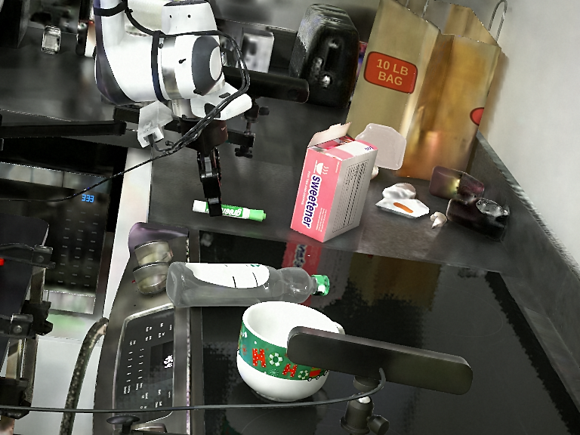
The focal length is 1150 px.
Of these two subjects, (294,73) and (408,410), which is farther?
(294,73)

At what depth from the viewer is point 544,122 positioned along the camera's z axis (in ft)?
6.612

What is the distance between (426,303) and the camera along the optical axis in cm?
176.9

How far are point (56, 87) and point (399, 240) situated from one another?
2.801ft

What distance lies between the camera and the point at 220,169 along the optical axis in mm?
1871

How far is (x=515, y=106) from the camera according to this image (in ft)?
7.146

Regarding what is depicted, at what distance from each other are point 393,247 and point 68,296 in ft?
2.902

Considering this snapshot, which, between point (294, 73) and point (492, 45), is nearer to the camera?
point (492, 45)

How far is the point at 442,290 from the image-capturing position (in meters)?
1.824

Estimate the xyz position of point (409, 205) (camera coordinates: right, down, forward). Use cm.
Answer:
(22.1, -2.2, 212.6)

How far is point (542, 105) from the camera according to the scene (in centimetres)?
203.8

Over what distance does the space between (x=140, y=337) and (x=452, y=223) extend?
765 mm

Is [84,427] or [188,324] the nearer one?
[188,324]

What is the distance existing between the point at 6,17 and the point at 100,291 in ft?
2.177

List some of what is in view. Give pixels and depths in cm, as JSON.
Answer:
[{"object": "pink sweetener box", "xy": [333, 207], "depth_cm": 190.5}, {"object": "clear bottle", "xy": [211, 291], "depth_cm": 157.5}, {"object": "dark rounded block", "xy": [486, 215], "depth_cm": 206.4}, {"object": "dark maroon block", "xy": [448, 178], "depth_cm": 221.0}, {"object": "black toaster", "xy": [332, 75], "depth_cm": 263.5}]

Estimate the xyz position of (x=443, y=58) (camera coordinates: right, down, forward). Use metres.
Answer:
(0.301, -0.311, 2.249)

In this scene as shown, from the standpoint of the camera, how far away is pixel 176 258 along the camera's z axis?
5.753 feet

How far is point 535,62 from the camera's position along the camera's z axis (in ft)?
6.899
